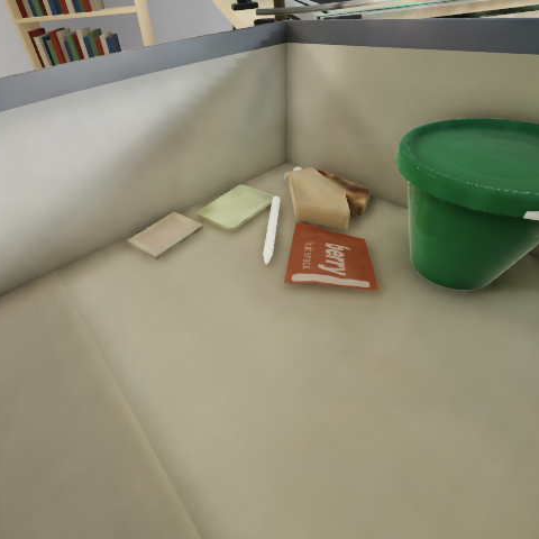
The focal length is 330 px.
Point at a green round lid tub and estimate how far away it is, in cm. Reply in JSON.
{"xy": [482, 168], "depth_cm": 14.6}
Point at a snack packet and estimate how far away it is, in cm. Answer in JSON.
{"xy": [343, 268], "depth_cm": 19.8}
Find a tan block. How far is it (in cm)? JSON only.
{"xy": [310, 200], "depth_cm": 24.1}
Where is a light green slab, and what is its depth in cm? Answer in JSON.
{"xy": [225, 210], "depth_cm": 25.7}
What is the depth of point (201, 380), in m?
0.16
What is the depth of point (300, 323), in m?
0.18
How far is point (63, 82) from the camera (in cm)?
19.0
